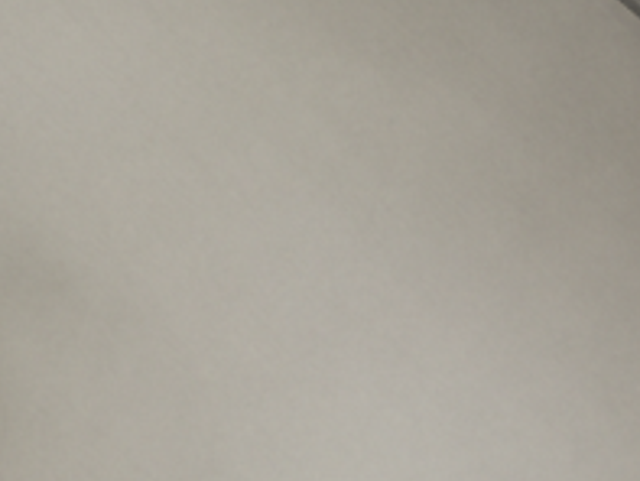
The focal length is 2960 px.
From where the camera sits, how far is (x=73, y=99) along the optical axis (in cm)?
139.4

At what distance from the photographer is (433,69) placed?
141.4cm

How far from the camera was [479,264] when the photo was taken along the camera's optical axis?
1.368m

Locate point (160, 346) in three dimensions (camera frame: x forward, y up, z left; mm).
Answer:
(1339, -48, 72)

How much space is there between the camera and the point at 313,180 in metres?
1.383

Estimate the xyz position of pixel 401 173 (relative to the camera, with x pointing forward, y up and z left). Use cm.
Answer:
(138.7, 3.1, -3.8)

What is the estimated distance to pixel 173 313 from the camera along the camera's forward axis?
1.347 metres

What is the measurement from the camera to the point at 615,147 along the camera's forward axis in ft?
4.597

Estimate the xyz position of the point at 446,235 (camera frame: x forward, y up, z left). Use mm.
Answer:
(1374, 2, -59)

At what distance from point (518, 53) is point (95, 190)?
0.215 metres

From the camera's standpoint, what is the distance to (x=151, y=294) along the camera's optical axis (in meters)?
1.351

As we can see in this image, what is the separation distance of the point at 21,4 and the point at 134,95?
0.240 feet

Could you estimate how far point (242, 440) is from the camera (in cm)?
132.1

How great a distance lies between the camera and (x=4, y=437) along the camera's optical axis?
1.314 meters

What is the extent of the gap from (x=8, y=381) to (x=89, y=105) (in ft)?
0.480
